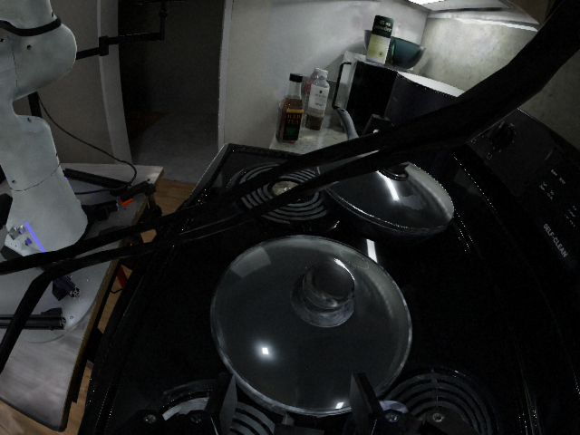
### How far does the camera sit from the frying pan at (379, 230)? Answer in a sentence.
The camera is 373 millimeters from the frying pan at (379, 230).

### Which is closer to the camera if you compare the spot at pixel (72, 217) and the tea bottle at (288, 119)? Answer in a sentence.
The spot at pixel (72, 217) is closer.

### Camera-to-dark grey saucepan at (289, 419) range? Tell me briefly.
165 millimeters.

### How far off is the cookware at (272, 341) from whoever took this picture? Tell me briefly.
Looks like 191 millimeters.

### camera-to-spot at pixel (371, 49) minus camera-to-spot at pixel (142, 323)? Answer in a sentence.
The spot at pixel (371, 49) is farther by 565 millimeters.

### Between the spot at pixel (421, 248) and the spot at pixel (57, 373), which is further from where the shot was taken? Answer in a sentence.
That's the spot at pixel (421, 248).

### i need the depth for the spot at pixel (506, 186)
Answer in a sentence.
I'd estimate 371 millimeters.

